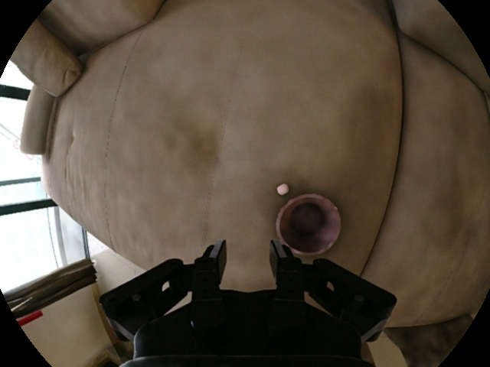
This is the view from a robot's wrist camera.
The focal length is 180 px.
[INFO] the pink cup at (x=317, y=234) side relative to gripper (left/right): Right
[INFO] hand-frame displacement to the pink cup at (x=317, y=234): Right: 9.8 cm, down: 2.0 cm and forward: 9.6 cm
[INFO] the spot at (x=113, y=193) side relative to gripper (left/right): Left
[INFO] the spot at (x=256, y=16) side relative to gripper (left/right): Right
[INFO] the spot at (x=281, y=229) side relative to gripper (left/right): Right
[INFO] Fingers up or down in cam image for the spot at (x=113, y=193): Up
